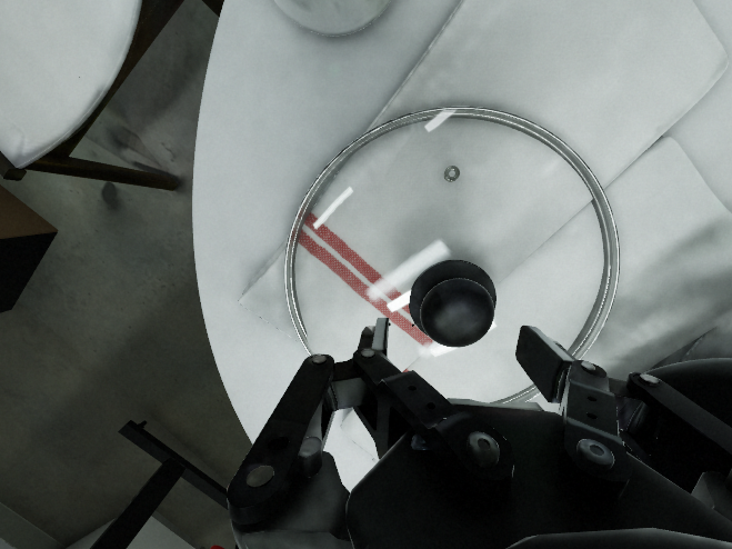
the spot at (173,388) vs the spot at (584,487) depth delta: 1.147 m.
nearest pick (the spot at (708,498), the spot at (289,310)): The spot at (708,498).
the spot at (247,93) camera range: 0.206 m.
